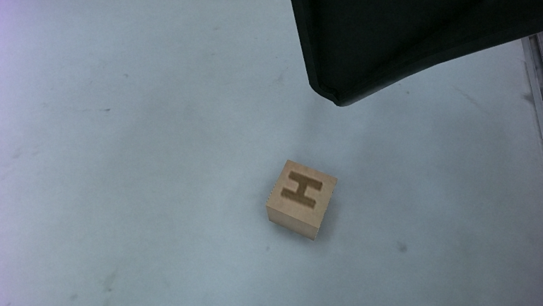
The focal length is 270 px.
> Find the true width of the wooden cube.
29 mm.
